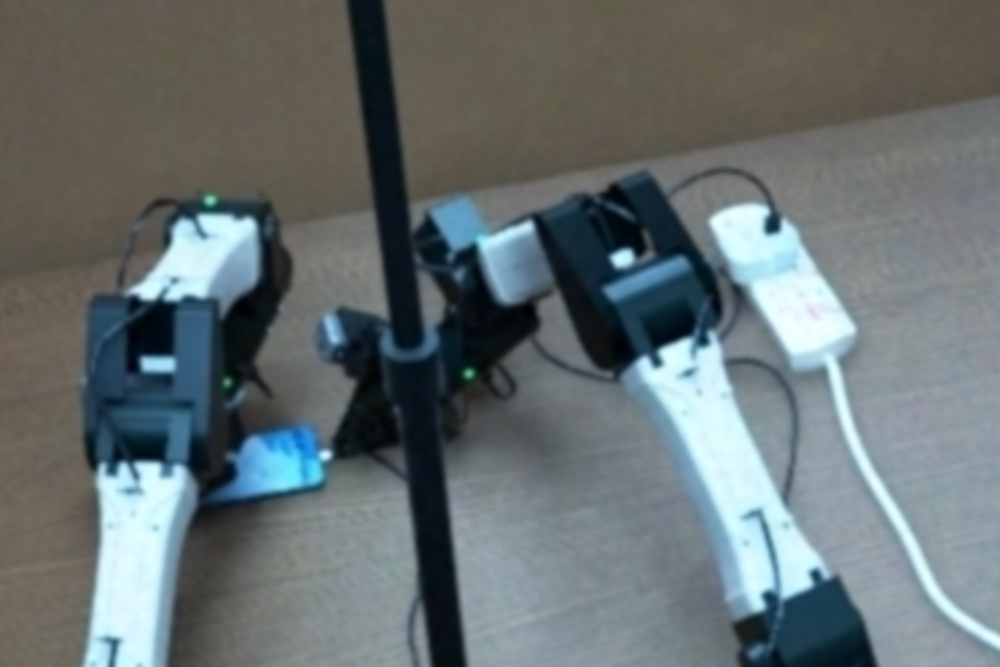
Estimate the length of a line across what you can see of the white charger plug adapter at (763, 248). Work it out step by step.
Real size: about 6.9 cm
Endpoints: (720, 260), (798, 240)
Apparent size = sqrt((798 - 720)^2 + (260 - 240)^2) = 81 px
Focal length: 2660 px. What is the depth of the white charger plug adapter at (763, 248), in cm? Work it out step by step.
Distance from the camera = focal length * real size / apparent size = 2660 * 6.9 / 81 = 226.6 cm
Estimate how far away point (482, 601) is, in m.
2.114
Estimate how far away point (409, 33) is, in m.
2.357
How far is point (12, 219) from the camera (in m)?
2.412
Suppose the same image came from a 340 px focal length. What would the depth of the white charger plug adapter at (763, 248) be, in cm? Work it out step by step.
Distance from the camera = focal length * real size / apparent size = 340 * 6.9 / 81 = 29.0 cm
